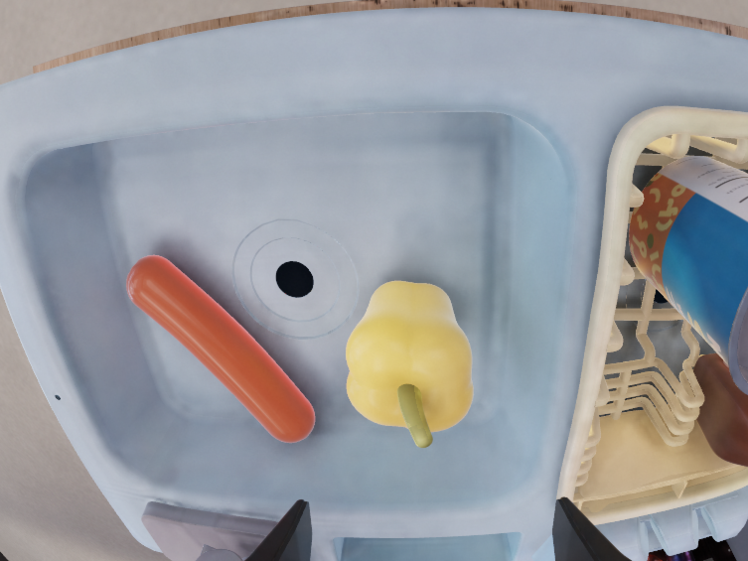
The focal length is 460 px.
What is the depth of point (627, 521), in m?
0.189
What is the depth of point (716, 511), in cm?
18.5
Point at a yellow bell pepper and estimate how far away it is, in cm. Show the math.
Position in the image: (405, 376)
Opposite edges: (355, 327), (473, 391)
Span in pixels = √((473 - 355)² + (391 - 327)²) = 134 px
Physical span ≈ 4.8 cm
Depth = focal length × physical span / span in pixels = 460 × 4.8 / 134 = 16.5 cm
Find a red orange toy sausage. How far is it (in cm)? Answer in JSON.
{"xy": [261, 375], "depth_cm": 19.4}
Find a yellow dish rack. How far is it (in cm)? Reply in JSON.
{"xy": [647, 461], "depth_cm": 18.7}
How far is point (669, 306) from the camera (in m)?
0.211
